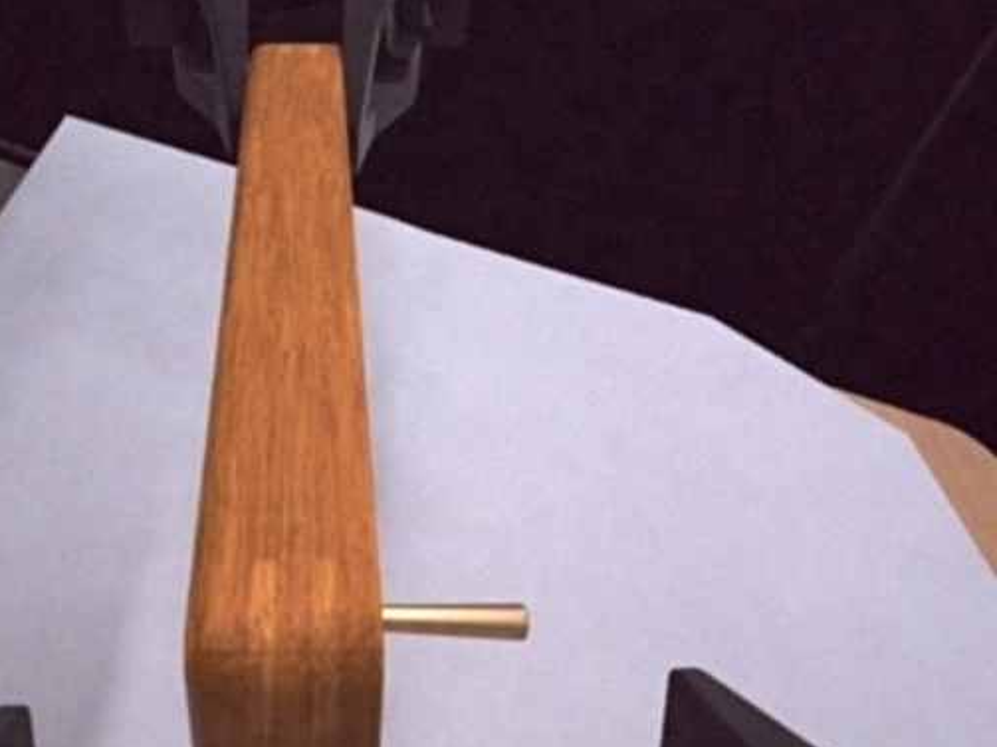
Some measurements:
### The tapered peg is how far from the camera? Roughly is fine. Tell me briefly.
The tapered peg is at a depth of 23cm.

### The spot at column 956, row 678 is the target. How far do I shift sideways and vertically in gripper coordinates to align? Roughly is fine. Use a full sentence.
It's 26cm to the right and 24cm down in the gripper's frame.

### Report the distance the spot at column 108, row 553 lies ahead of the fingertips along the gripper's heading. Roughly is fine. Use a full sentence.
Projected onto the approach axis, the distance from the fingertips to the spot at column 108, row 553 comes to 23cm.

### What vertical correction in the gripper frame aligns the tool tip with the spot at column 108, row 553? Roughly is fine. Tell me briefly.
Move the gripper 14cm down.

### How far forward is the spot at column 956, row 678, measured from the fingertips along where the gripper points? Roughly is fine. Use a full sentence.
The gripper's remaining advance to be level with the spot at column 956, row 678 is 27cm.

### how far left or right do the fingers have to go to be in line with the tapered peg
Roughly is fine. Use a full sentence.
The horizontal offset in the image from the tool tip to the tapered peg is 4cm to the right.

